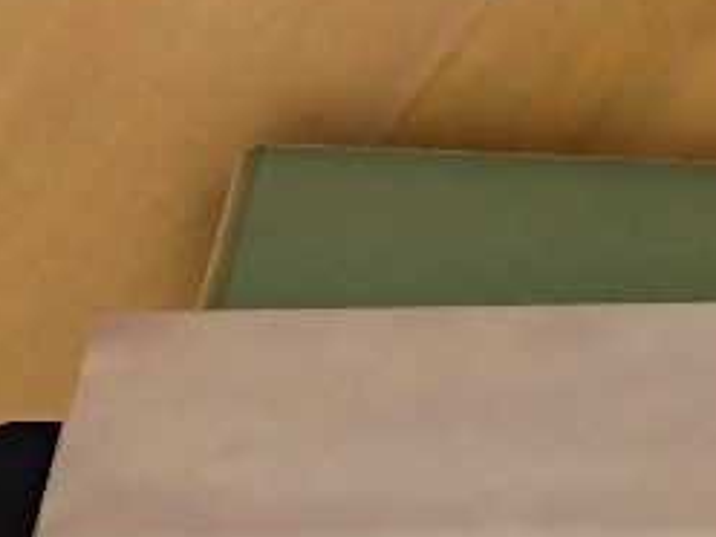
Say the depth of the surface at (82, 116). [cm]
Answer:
13.7 cm
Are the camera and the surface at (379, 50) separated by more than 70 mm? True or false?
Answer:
true
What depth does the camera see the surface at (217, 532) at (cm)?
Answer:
6.9 cm
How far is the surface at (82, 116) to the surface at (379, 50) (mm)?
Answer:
16 mm
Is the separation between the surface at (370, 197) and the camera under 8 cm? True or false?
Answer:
false
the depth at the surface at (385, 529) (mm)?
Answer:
69 mm
